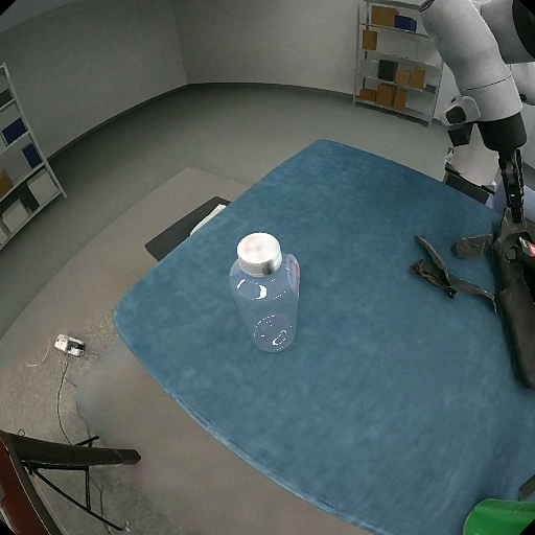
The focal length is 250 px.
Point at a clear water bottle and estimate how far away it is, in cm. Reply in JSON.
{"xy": [260, 306], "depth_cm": 19.2}
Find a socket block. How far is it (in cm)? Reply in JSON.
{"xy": [65, 346], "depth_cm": 108.5}
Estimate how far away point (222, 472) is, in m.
0.760
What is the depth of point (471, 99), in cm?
19.2
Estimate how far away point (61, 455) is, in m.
0.401
